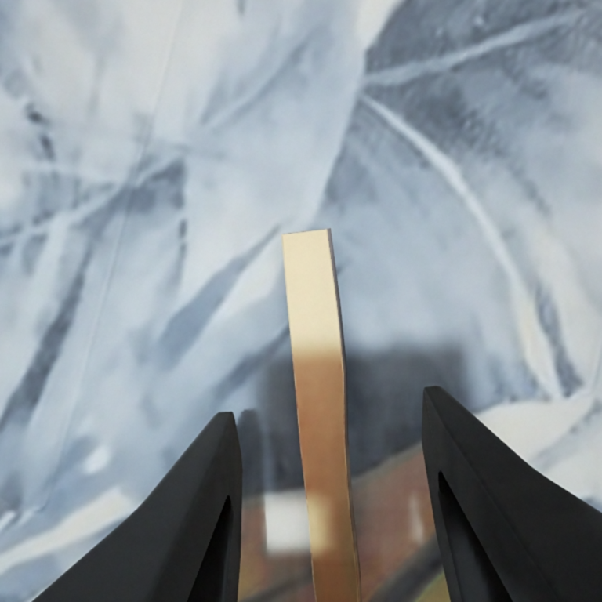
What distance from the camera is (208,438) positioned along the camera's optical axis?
9.9 cm

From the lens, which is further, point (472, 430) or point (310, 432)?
point (310, 432)

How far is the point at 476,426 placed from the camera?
0.089m

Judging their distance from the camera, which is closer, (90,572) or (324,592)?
(90,572)

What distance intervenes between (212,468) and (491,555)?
0.131 ft

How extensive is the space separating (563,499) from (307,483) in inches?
2.94

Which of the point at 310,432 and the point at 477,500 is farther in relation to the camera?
the point at 310,432

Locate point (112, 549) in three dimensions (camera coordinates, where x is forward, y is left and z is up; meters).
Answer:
(0.070, 0.022, -0.029)

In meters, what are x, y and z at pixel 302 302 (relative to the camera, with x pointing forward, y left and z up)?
(0.130, 0.000, 0.000)

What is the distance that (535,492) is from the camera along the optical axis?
0.230 ft

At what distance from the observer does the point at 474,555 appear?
9.4 centimetres

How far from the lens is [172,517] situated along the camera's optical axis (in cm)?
7.6

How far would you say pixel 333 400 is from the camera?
0.436ft

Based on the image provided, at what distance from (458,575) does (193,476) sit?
4.3 cm

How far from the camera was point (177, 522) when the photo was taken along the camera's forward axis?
0.075m

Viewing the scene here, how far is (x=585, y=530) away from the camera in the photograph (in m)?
0.062

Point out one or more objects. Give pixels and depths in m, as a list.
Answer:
- tan strip (301, 266): 0.129 m
